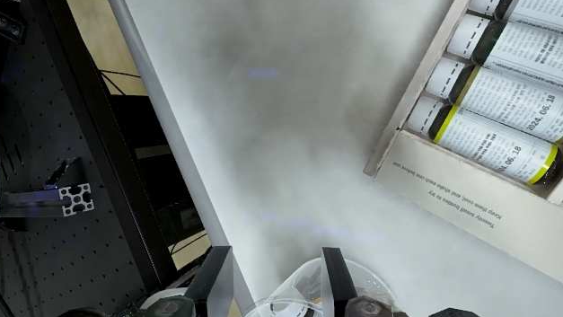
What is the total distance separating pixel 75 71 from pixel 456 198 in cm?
40.8

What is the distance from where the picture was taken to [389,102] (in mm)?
212

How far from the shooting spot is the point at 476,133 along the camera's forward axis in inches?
6.57

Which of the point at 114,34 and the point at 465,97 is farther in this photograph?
the point at 114,34

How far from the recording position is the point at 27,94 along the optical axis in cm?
39.1

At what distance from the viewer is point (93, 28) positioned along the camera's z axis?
151.1cm

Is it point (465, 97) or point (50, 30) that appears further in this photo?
point (50, 30)

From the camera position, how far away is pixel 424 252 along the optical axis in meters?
0.21

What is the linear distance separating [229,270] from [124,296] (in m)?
0.30

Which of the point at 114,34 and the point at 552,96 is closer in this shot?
the point at 552,96

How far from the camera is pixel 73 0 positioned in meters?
1.56

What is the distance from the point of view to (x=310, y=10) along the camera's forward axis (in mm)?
231

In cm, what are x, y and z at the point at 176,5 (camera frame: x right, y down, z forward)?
(-9.9, -14.5, 29.5)

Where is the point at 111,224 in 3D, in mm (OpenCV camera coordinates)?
(-184, 71, 339)

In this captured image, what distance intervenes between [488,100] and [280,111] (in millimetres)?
147

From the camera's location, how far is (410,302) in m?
0.23

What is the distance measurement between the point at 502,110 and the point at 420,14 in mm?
81
